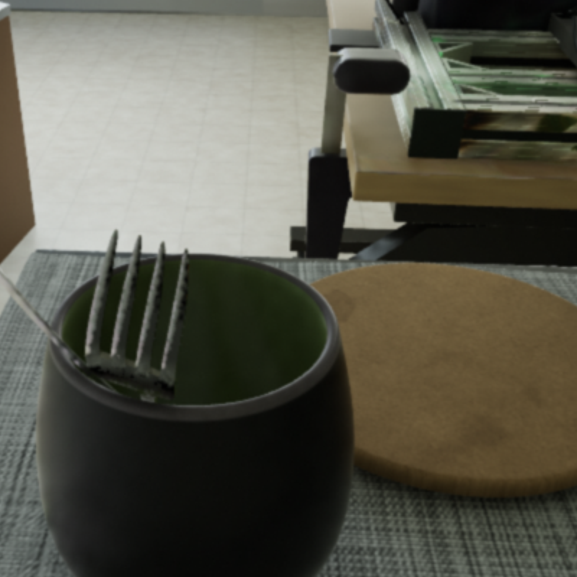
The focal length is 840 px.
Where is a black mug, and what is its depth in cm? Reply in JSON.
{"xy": [214, 509], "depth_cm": 23.1}
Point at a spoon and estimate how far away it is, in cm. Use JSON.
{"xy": [41, 325], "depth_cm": 21.3}
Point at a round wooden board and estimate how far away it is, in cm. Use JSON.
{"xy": [508, 408], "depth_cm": 37.9}
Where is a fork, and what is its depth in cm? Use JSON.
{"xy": [113, 361], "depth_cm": 20.5}
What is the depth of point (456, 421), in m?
0.372
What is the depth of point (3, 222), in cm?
200.0
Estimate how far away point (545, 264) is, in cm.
71.5
